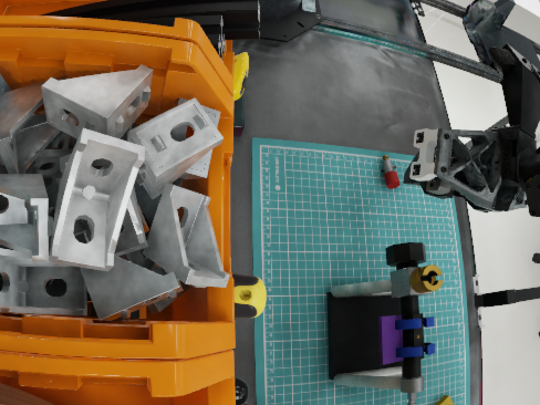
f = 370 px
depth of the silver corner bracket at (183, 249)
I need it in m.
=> 0.120
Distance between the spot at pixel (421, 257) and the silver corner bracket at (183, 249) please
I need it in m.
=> 0.273
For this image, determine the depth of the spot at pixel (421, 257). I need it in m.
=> 0.328
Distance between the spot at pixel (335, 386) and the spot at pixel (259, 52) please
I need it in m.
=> 0.448
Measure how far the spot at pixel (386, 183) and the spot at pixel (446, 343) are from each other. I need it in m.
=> 0.229
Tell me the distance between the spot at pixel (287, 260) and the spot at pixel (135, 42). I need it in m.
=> 0.326
